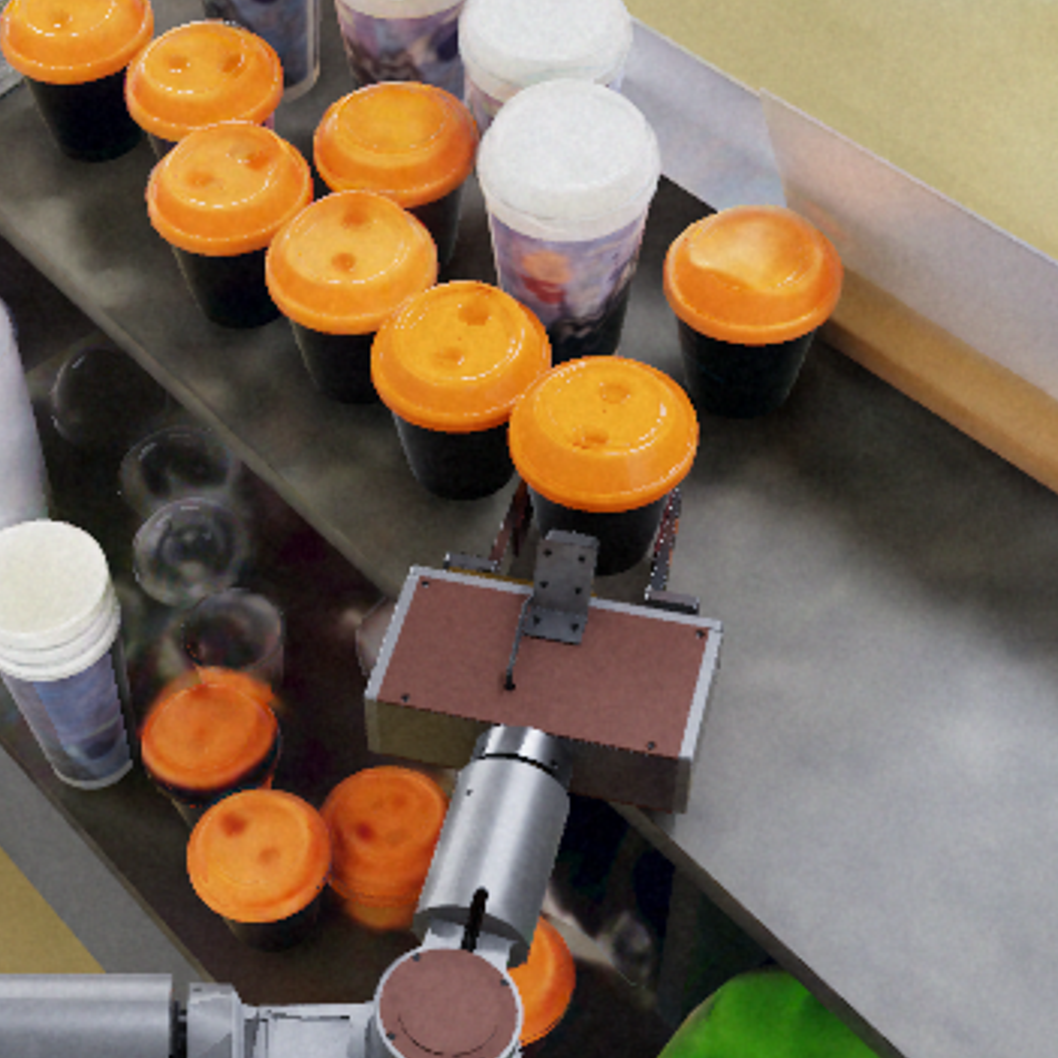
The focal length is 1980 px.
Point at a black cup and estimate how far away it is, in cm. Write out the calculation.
Location: (743, 366)
Edges: (681, 363), (798, 376)
Apparent size = sqrt((798 - 681)^2 + (376 - 363)^2) = 118 px
True size ≈ 6.1 cm
Distance = focal length * true size / apparent size = 1980 * 6.1 / 118 = 102.4 cm
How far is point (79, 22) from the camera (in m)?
1.13
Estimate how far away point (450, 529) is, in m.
1.03
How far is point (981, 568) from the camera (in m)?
1.00
